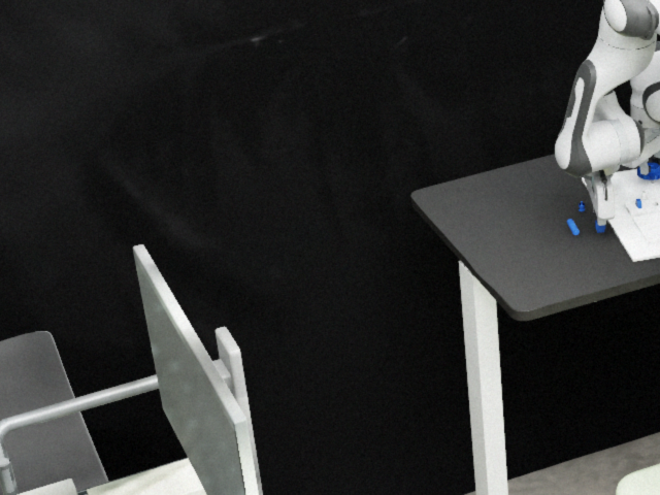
1. depth check: the spot at pixel (533, 225) beyond the flat grey panel located at (216, 415)? Write 1 for yes and 0 for no.
1
2. Compute the depth of the spot at pixel (603, 14) in camera coordinates. Answer in meters.
Around 3.05m.
3. What's farther from the viewpoint: the spot at pixel (477, 316) or the spot at pixel (563, 465)?
The spot at pixel (563, 465) is the farther one.
